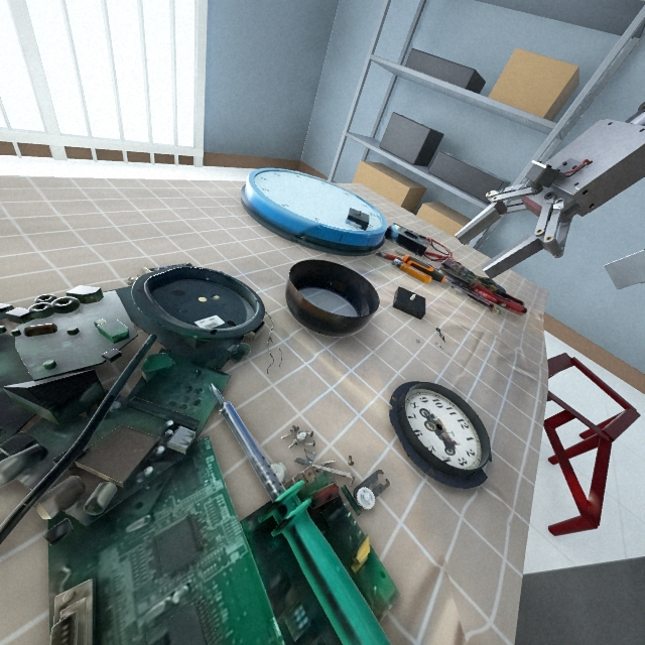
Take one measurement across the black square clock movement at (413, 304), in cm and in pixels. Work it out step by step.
Physical span ≈ 6.0 cm
Opposite edges: (394, 295), (426, 310)
Apparent span = √((426 − 394)² + (310 − 295)²) = 35 px
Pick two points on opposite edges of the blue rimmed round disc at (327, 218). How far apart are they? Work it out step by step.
Physical span ≈ 32.9 cm
Opposite edges: (244, 185), (384, 241)
Apparent span = √((384 − 244)² + (241 − 185)²) = 151 px
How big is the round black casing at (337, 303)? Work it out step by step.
Physical span ≈ 12.3 cm
Opposite edges: (287, 278), (370, 319)
Apparent span = √((370 − 287)² + (319 − 278)²) = 93 px
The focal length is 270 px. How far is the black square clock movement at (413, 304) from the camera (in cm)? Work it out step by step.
Depth = focal length × physical span / apparent span = 270 × 6.0 / 35 = 46.3 cm
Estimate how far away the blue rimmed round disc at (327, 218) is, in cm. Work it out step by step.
Depth = focal length × physical span / apparent span = 270 × 32.9 / 151 = 58.8 cm
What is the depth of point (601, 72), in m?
1.162
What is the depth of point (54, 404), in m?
0.189
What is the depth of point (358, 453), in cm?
26.6
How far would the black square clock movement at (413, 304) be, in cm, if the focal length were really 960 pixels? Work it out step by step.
Depth = focal length × physical span / apparent span = 960 × 6.0 / 35 = 164.6 cm
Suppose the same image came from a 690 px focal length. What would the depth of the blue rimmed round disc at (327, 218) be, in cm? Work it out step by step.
Depth = focal length × physical span / apparent span = 690 × 32.9 / 151 = 150.3 cm
